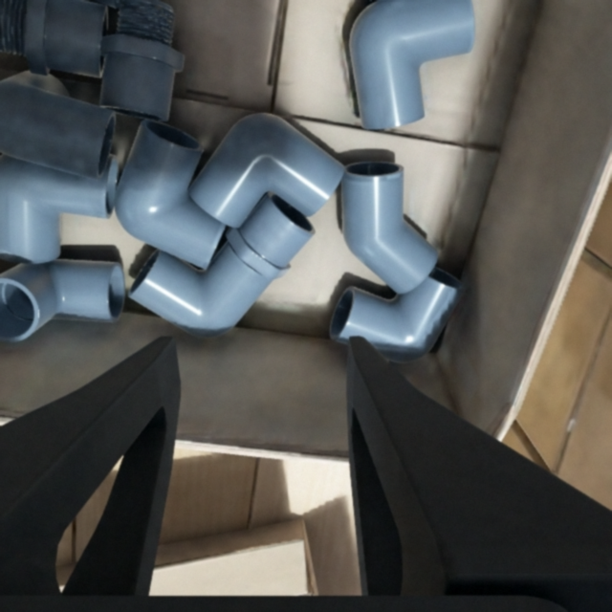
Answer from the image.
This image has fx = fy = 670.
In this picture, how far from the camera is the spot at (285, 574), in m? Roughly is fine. 0.33 metres
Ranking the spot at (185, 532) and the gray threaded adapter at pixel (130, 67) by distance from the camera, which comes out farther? the spot at (185, 532)
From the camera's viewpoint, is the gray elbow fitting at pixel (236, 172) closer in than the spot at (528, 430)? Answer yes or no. yes
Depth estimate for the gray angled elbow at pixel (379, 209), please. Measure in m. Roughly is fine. 0.27 metres
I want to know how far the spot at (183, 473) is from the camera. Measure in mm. 368 millimetres
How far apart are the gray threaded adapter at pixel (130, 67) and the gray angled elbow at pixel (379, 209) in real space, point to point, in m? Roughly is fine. 0.11 metres
